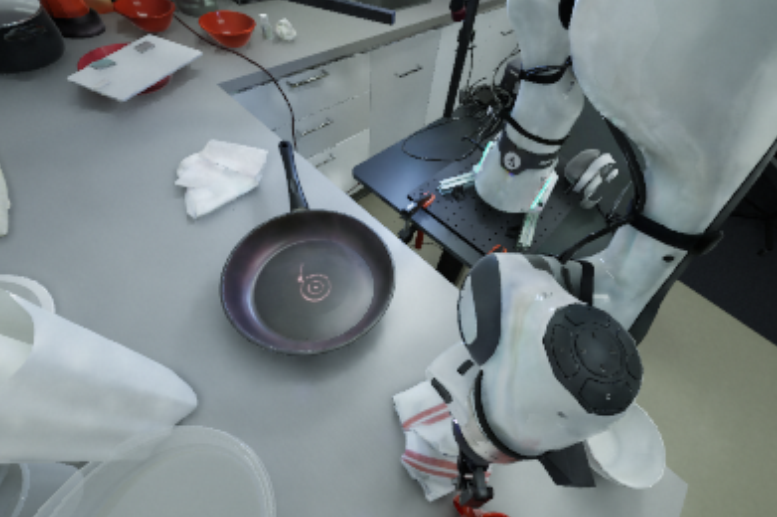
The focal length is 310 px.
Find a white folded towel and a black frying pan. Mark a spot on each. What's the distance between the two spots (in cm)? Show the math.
White folded towel: pixel (223, 177), depth ≈ 70.2 cm
Black frying pan: pixel (275, 305), depth ≈ 58.2 cm
Offset across the image ≈ 32.9 cm
Depth offset = 70.2 - 58.2 = 12.0 cm
Total distance = √(offset across the image² + depth offset²) = √(32.9² + 12.0²) = 35.0 cm
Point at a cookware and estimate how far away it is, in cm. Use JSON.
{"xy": [0, 2], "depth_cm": 75.7}
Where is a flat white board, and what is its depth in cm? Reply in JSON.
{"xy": [144, 60], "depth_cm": 83.5}
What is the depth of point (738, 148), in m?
0.168
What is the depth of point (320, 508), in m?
0.439
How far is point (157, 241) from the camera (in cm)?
62.0
